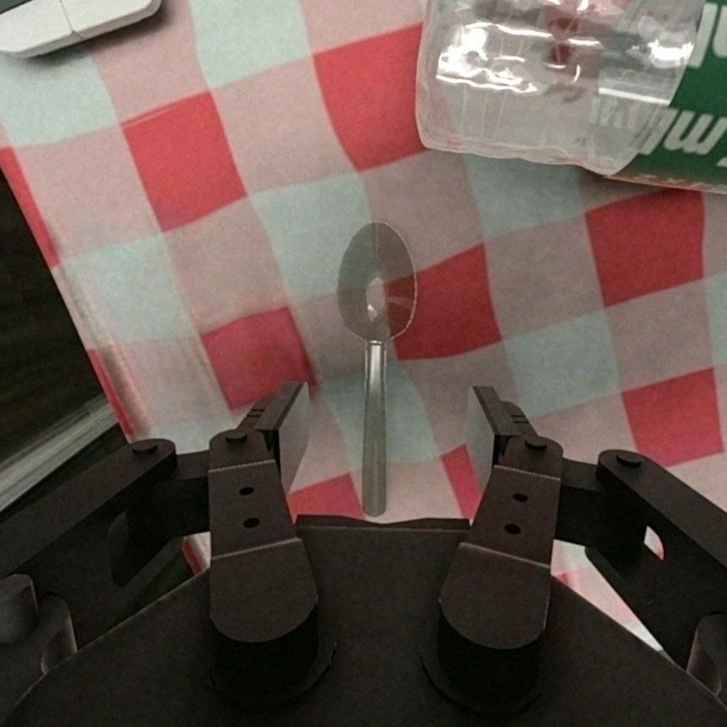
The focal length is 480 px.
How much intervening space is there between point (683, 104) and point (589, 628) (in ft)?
0.397

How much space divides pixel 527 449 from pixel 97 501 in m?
0.086

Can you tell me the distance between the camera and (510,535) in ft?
0.234

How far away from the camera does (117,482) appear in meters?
0.095

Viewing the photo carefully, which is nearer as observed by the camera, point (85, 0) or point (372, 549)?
point (372, 549)

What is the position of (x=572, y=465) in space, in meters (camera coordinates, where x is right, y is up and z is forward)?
(0.048, -0.023, 0.109)

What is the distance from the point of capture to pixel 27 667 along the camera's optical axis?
0.067 meters

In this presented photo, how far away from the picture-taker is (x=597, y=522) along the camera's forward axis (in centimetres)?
10.2

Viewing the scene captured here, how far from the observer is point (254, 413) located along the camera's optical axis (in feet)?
0.453

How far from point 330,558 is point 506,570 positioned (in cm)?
2.8

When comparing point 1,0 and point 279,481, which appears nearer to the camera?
point 279,481

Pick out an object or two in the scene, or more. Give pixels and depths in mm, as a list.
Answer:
- transparent spoon (359, 257): 180 mm
- clear plastic bottle (676, 57): 107 mm

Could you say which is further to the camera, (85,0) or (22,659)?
(85,0)

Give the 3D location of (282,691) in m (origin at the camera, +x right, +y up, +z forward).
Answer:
(-0.009, -0.036, 0.055)

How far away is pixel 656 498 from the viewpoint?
8.8 centimetres

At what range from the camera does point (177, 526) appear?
0.109m

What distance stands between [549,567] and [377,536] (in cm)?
2.9

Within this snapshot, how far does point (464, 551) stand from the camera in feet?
0.212
